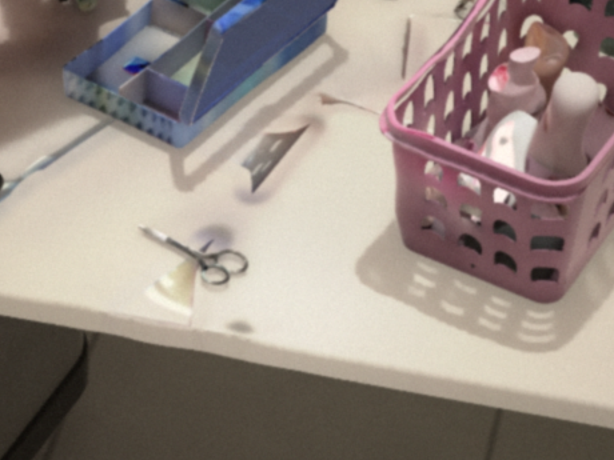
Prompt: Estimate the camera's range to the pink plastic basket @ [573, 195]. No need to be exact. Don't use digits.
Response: one hundred ninety-nine centimetres

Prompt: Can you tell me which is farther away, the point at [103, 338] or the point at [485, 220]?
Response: the point at [103, 338]

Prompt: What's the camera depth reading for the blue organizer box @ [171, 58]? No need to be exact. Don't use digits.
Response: two hundred twenty-four centimetres

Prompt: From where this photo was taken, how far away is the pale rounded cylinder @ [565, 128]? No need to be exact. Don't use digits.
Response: two hundred thirteen centimetres

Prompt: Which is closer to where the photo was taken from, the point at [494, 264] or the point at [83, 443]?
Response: the point at [494, 264]

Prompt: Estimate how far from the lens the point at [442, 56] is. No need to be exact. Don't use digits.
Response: two hundred nine centimetres

